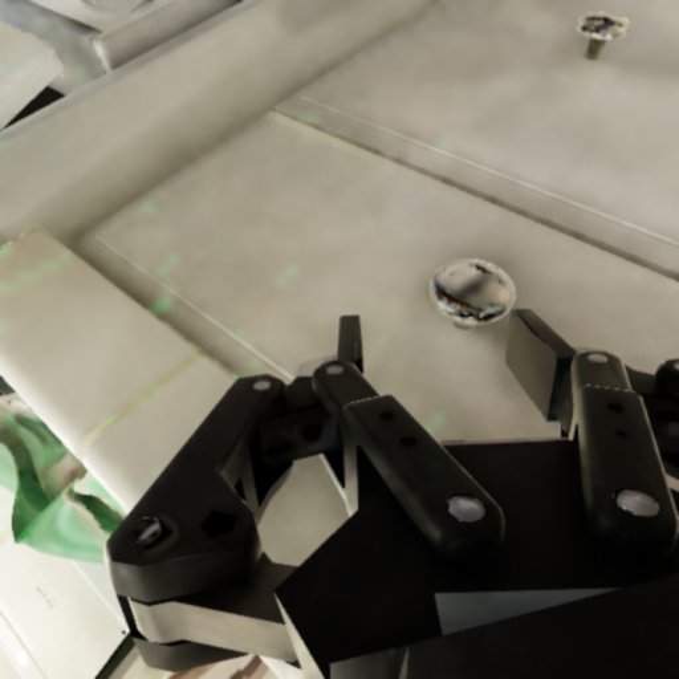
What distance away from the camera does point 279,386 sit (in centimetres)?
11.6

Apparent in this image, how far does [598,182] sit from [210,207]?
197 mm

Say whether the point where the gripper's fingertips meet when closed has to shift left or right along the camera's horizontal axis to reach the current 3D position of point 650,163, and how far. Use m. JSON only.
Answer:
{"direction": "right", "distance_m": 0.127}

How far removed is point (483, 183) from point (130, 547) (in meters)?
0.234

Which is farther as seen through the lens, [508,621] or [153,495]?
[153,495]

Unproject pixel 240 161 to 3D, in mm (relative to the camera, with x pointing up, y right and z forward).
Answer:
(101, -56, 271)

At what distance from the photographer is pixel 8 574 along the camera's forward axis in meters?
0.623

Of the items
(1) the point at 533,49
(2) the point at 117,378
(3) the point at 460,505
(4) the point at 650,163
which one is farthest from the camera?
(1) the point at 533,49

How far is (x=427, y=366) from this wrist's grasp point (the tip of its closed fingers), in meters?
0.020

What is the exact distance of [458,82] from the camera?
11.95 inches

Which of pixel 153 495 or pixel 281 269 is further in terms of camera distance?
pixel 281 269

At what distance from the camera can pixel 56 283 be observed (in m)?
0.210

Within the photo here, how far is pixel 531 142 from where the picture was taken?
26.2 centimetres

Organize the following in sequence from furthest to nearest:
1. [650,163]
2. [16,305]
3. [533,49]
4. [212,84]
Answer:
[533,49] > [212,84] > [650,163] > [16,305]

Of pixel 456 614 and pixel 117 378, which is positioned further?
pixel 117 378

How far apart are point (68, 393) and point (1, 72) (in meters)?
0.154

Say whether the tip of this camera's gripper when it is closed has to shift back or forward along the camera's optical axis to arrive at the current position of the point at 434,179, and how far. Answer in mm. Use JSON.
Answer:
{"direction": "forward", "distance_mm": 87}

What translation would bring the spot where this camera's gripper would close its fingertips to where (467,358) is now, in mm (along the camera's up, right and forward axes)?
(-9, 17, 16)

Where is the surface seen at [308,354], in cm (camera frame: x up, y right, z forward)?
(-0.6, -1.3, 19.2)

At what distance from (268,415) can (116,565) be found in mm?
45

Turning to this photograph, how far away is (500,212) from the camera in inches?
9.31

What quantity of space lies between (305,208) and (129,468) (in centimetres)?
14.9

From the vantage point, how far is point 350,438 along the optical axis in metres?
0.101

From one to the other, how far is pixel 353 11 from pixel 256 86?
3.87 inches

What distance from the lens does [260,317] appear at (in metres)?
0.205

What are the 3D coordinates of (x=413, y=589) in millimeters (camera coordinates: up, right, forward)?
(-35, 10, 68)

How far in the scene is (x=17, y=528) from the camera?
0.223 m
